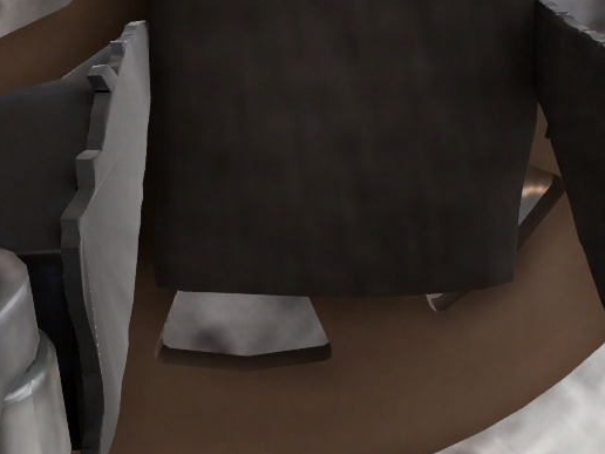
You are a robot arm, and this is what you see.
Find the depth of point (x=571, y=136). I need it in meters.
0.112
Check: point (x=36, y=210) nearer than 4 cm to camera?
No
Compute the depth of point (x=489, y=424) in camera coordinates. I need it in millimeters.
140
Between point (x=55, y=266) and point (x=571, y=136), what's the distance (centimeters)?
6.0
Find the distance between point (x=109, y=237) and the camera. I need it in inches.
3.5
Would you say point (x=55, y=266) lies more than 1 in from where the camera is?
Yes
